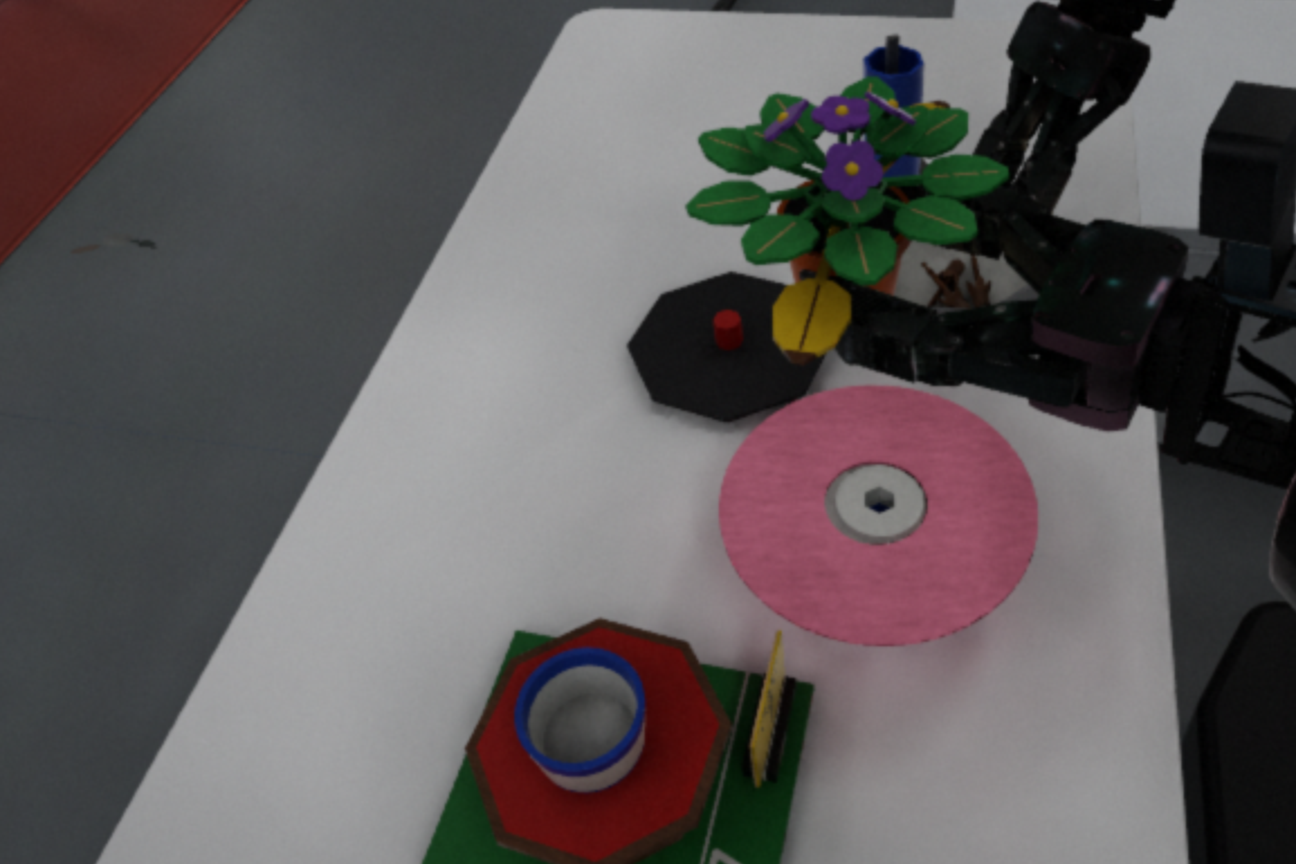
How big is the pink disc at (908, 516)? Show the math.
Real size ≈ 19.4 cm
Endpoints: (718, 516), (1037, 516)
Apparent size = 1037 - 718 = 319 px
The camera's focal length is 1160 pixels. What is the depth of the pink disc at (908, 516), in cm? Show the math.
Distance = focal length × real size / apparent size = 1160 × 19.4 / 319 = 70.5 cm
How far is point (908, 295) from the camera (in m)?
0.94
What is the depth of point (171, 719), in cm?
161.4
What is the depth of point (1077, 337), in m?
0.49
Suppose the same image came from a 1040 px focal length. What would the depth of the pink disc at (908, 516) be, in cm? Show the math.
Distance = focal length × real size / apparent size = 1040 × 19.4 / 319 = 63.2 cm
